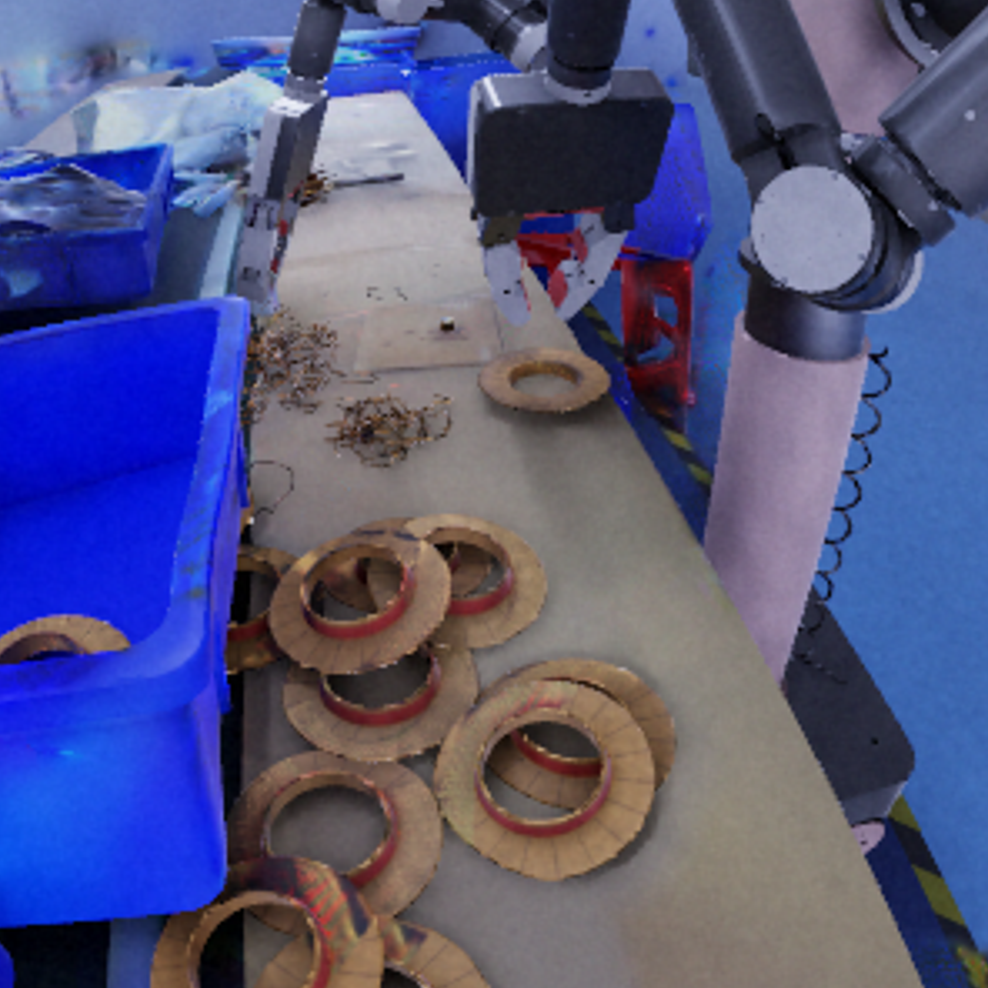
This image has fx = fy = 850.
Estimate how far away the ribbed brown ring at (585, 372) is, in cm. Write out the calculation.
Actual size ≈ 13.5 cm
Edge pixels: (477, 380), (609, 380)
Apparent size = 609 - 477 = 132 px
Distance = focal length * actual size / apparent size = 850 * 13.5 / 132 = 86.9 cm
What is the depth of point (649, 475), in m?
0.736
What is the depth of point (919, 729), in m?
1.437
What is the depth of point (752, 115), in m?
0.373
